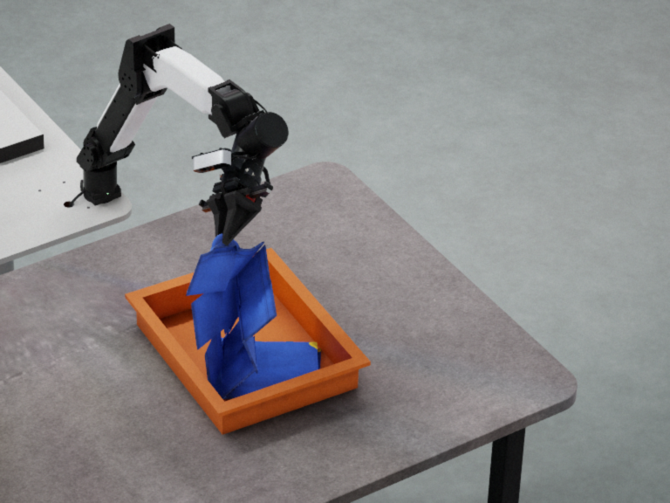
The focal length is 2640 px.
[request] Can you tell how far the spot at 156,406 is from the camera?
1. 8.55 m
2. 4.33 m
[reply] 2
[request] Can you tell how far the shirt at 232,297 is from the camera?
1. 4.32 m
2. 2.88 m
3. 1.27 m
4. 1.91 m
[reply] 1
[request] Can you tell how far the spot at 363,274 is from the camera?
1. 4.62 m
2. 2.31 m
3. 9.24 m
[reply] 1
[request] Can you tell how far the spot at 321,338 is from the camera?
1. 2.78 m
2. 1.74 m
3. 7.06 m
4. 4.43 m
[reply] 4
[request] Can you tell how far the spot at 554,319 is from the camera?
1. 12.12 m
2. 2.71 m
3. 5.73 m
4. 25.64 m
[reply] 3
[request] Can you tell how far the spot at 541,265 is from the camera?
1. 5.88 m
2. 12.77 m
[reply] 1
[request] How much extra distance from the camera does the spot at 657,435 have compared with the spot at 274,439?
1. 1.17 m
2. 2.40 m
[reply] 1
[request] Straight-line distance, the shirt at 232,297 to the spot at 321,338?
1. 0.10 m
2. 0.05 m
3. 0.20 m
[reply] 3
